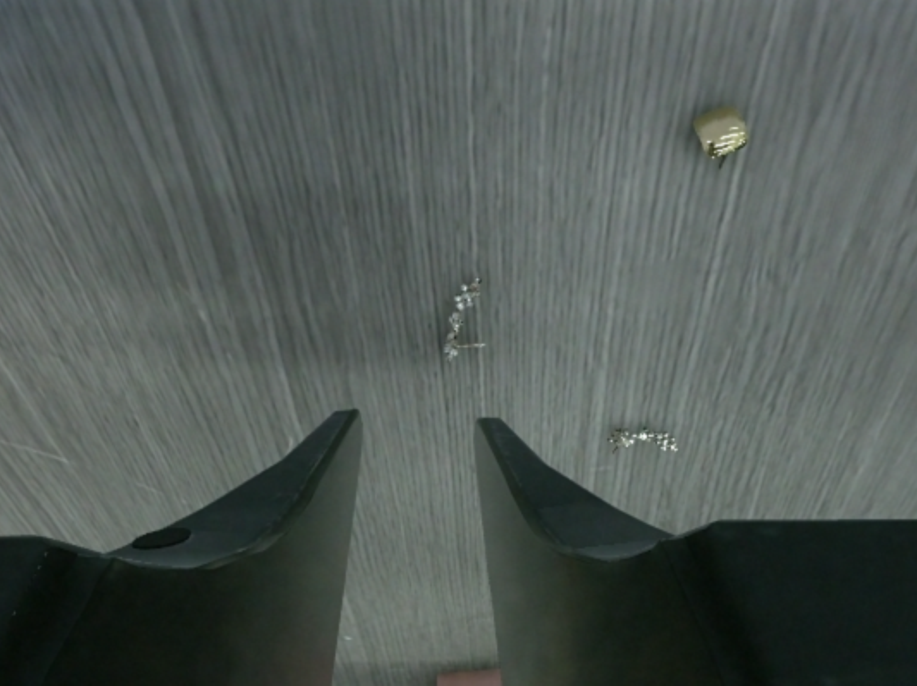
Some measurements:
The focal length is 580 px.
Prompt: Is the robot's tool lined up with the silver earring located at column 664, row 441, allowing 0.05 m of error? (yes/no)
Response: no

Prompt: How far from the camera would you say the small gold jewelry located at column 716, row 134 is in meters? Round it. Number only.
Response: 0.14

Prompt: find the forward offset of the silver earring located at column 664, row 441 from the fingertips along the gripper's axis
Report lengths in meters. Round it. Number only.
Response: 0.02

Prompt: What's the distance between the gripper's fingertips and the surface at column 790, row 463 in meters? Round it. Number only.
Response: 0.15

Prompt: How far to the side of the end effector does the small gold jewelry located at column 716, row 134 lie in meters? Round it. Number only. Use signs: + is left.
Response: -0.07

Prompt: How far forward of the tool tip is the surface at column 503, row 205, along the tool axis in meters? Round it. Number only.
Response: 0.05

